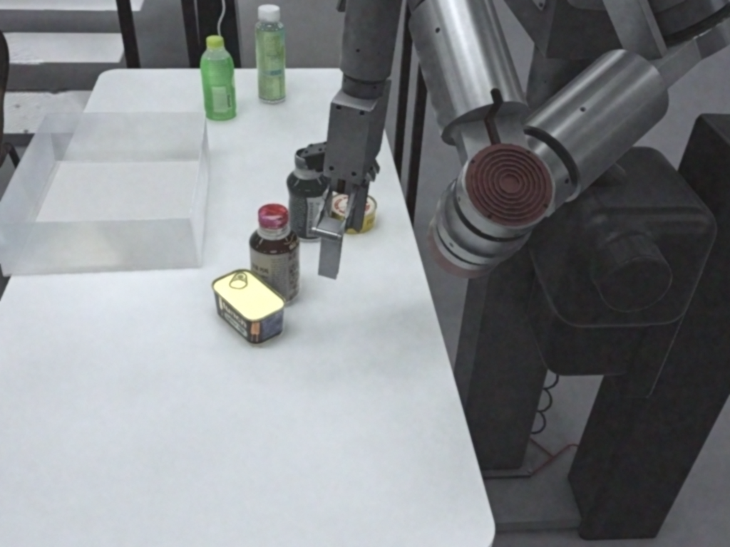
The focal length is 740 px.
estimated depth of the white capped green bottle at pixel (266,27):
4.6 feet
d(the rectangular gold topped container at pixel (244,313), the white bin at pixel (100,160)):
1.8 feet
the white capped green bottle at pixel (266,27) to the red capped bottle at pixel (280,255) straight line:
2.1 feet
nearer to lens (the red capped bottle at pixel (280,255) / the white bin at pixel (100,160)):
The red capped bottle
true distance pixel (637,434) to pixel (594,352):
0.9 feet
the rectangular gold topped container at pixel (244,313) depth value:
3.0 feet
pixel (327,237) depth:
2.4 feet
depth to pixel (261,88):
4.8 feet
